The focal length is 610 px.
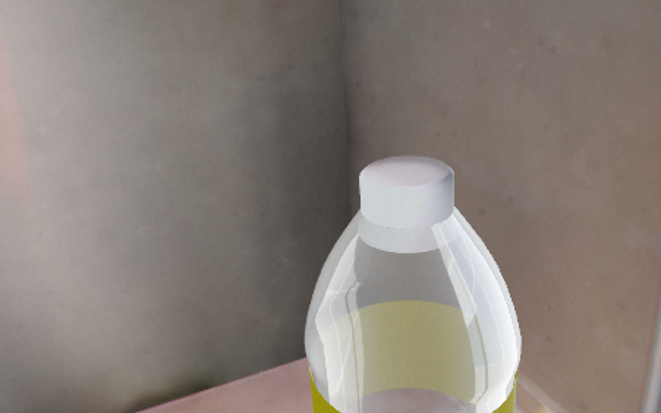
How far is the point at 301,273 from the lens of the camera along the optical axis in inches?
50.59

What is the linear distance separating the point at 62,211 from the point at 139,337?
0.986ft

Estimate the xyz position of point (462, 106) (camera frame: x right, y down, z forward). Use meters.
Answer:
(0.178, -0.136, 0.828)

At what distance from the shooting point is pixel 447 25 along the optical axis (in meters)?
0.816

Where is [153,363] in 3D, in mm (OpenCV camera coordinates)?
(-355, 315, 1214)

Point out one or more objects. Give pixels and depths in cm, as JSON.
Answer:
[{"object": "clear bottle", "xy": [441, 318], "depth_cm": 18.3}]

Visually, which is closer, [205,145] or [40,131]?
[40,131]

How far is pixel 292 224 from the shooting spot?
1.235 metres

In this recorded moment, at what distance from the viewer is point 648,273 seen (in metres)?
0.605

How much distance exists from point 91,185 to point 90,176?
0.016m

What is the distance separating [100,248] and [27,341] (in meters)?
0.217

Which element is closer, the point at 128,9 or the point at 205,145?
the point at 128,9

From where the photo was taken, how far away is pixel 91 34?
0.957m

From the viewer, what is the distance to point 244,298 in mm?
1248

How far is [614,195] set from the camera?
62.1cm

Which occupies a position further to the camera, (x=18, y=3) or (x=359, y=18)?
(x=359, y=18)

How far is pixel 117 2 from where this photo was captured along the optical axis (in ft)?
3.138

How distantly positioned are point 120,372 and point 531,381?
2.551ft
